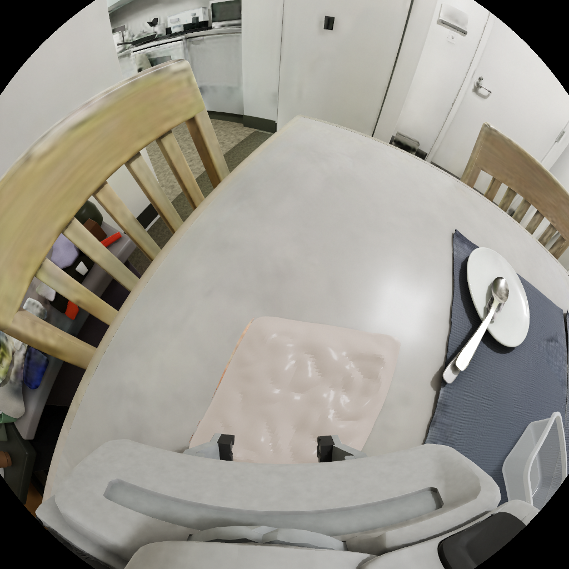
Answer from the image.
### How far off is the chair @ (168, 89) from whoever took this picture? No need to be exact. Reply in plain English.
It's roughly 9 inches from the lens.

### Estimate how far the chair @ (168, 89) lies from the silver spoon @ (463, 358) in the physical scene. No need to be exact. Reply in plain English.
They're about 19 inches apart.

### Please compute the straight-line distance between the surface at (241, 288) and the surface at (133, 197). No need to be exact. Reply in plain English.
About 44 inches, straight-line.

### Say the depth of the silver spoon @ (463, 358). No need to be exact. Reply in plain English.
Looks like 7 inches.

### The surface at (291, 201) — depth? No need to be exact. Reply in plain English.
Estimated at 10 inches.

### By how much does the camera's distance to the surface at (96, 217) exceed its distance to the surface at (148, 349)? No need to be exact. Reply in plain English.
Just about 16 inches.

